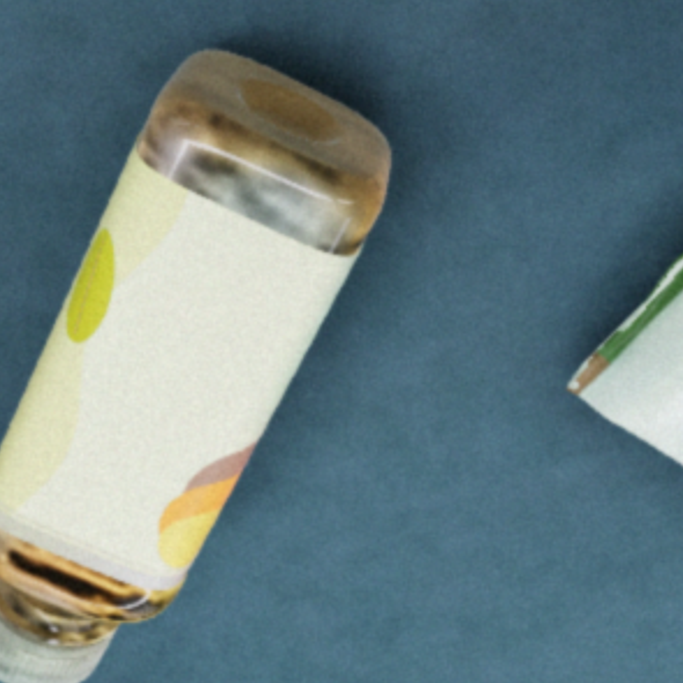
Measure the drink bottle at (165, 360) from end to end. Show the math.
Physical size ≈ 16.9 cm
Endpoints: (27, 636), (303, 86)
Size in the image = √((303 - 27)² + (636 - 86)²) = 615 px
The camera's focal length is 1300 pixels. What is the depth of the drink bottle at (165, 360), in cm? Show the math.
Distance = focal length · physical size / size in the image = 1300 · 16.9 / 615 = 35.7 cm
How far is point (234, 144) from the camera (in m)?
0.290
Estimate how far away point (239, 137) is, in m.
0.290
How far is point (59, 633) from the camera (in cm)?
35.9
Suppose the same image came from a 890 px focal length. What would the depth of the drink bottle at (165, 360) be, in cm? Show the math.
Distance = focal length · physical size / size in the image = 890 · 16.9 / 615 = 24.5 cm
